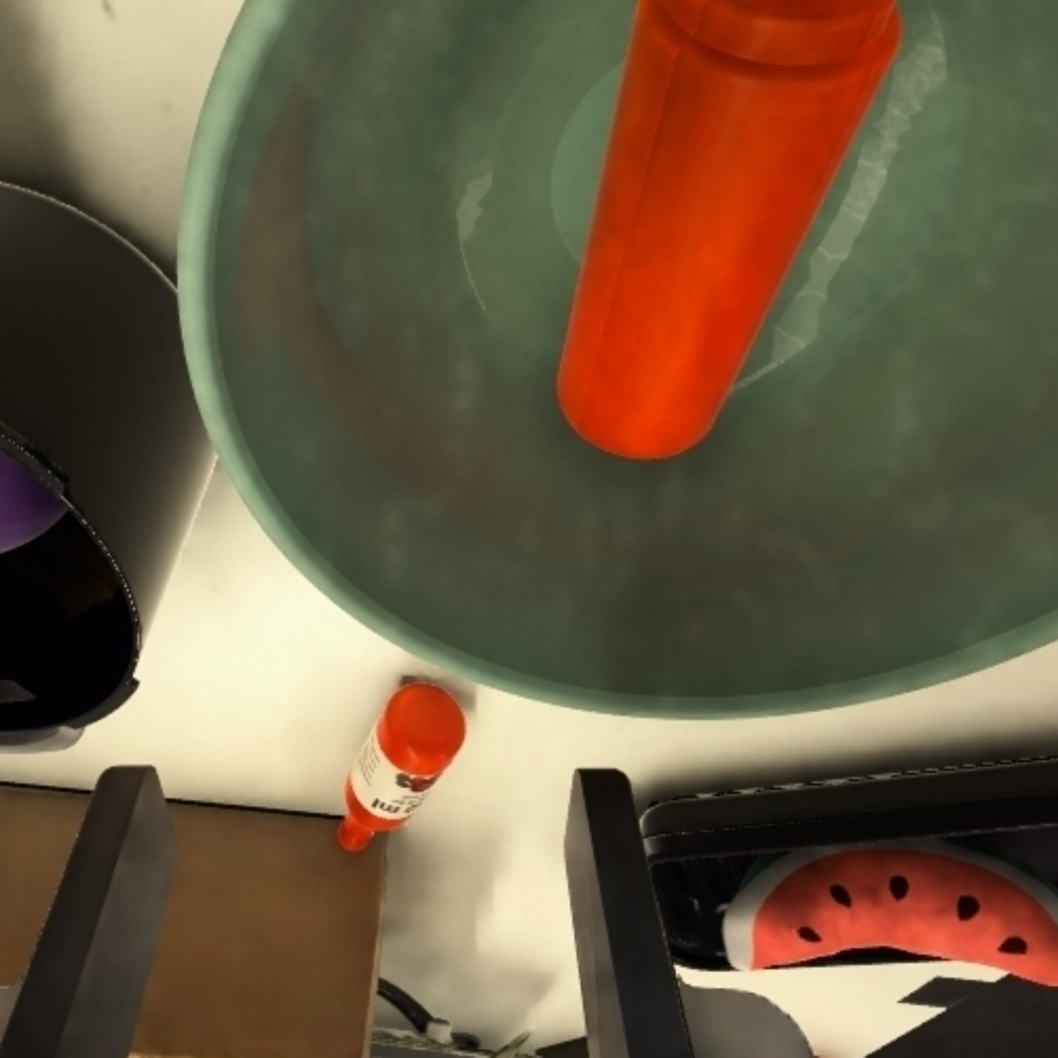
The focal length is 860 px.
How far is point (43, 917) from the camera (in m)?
0.37
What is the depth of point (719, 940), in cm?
43.9
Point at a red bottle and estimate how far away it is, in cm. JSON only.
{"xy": [784, 83], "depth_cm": 11.0}
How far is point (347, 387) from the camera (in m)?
0.16
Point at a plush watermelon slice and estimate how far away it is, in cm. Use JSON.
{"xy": [987, 909], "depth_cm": 33.3}
